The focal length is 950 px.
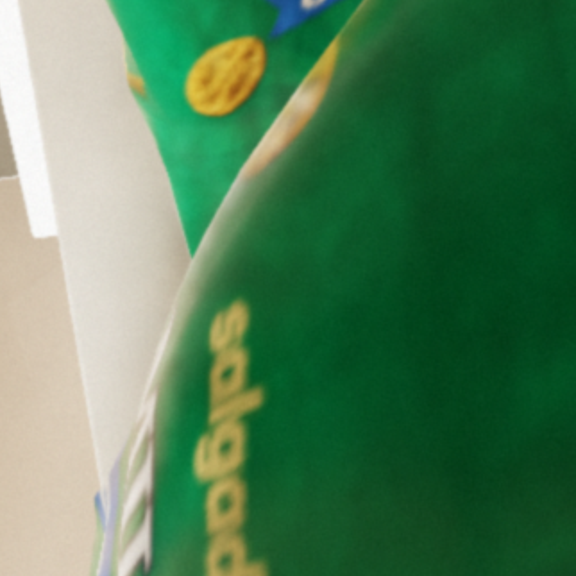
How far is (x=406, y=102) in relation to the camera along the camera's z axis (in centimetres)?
10.2

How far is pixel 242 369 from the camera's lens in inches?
4.15

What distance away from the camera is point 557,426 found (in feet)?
0.25

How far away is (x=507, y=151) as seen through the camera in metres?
0.09

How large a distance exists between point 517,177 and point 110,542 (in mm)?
93

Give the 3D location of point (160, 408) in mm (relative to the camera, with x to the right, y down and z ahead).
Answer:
(-17, 16, 122)

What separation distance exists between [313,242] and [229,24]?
7.47 inches

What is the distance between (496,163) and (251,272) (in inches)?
1.27

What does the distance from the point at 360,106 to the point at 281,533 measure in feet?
0.16

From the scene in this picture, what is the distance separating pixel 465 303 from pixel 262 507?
2.9cm

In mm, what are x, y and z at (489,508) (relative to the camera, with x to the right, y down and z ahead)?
(16, 18, 77)

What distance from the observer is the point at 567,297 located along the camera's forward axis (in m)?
0.08

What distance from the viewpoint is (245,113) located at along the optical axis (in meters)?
0.30

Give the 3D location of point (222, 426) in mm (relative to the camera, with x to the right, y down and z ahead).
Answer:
(-7, 15, 105)

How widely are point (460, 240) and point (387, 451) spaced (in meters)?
0.02

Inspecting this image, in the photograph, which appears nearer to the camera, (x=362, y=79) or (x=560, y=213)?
(x=560, y=213)

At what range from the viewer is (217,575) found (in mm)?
97

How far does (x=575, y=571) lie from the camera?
0.07 m

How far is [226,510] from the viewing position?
9.9cm
